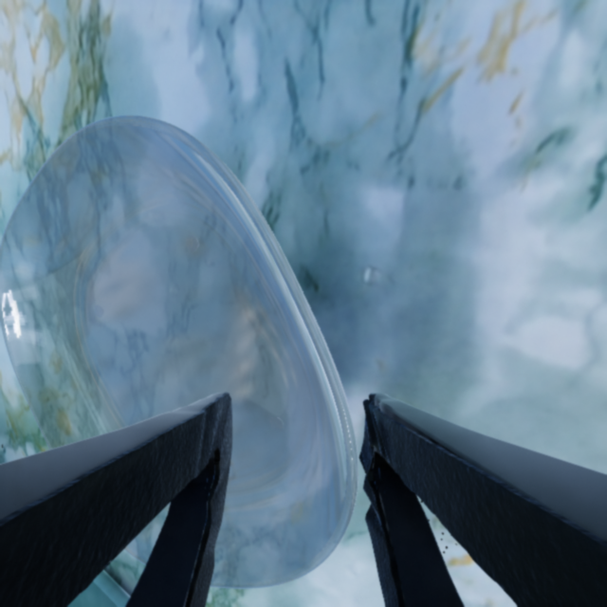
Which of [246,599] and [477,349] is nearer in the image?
[477,349]

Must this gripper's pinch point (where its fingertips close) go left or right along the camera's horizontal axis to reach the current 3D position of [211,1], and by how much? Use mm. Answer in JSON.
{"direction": "left", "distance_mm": 24}

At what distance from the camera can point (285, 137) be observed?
89 millimetres

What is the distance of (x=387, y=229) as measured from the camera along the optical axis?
8.2 cm

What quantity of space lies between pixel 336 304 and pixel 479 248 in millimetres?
37

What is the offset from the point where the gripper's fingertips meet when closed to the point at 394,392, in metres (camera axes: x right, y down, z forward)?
(0.025, -0.004, 0.013)

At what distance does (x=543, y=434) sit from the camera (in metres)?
0.077

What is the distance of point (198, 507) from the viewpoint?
0.061 meters

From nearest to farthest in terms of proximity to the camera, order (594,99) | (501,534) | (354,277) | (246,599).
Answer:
(501,534), (594,99), (354,277), (246,599)

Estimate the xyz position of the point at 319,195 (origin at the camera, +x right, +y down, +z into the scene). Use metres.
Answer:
(0.004, -0.028, 0.088)

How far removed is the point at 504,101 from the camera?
0.220ft

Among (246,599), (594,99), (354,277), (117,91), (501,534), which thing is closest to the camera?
(501,534)

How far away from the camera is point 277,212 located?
0.095 meters

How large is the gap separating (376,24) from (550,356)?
0.082 meters

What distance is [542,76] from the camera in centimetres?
6.4

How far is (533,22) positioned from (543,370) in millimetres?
68

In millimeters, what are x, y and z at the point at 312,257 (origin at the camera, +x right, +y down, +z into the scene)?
(2, -13, 93)

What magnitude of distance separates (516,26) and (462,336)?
2.45 inches

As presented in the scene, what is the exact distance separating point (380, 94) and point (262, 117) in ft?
0.105

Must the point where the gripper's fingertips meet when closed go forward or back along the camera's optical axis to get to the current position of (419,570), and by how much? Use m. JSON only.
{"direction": "back", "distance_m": 0.024}

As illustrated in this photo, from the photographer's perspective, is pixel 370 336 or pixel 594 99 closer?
pixel 594 99

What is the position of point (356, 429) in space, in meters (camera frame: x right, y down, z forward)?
(0.015, 0.037, 0.099)

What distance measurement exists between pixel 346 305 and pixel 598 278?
53 millimetres

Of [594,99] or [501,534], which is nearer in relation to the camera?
[501,534]

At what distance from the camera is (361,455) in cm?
7.7

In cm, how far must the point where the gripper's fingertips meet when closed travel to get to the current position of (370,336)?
3.0

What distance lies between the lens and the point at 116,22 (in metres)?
0.106
